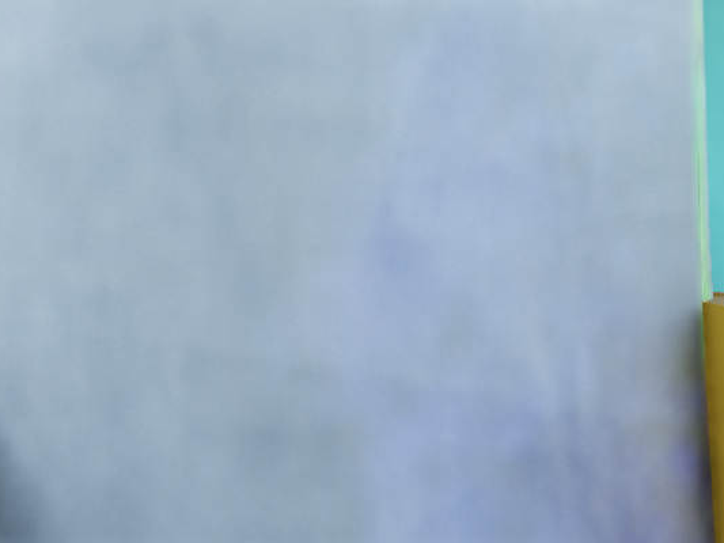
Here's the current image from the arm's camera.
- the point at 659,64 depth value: 0.071 m
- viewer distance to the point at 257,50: 0.068 m
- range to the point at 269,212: 0.068 m
